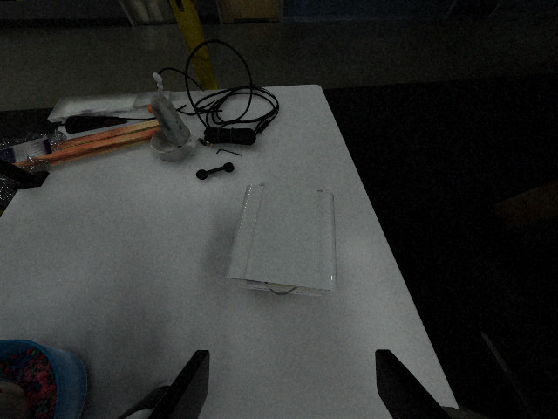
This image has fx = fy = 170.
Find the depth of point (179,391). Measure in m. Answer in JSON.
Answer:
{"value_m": 0.063}
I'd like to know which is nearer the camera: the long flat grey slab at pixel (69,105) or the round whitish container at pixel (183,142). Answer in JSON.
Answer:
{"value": "round whitish container"}
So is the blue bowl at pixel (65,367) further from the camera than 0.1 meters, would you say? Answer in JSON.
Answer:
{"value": true}
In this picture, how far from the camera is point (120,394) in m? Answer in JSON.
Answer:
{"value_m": 0.228}
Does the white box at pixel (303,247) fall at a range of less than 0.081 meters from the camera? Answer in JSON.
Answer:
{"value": false}
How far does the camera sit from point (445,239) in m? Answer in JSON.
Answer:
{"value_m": 1.153}
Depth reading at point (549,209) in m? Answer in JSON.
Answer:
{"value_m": 1.009}
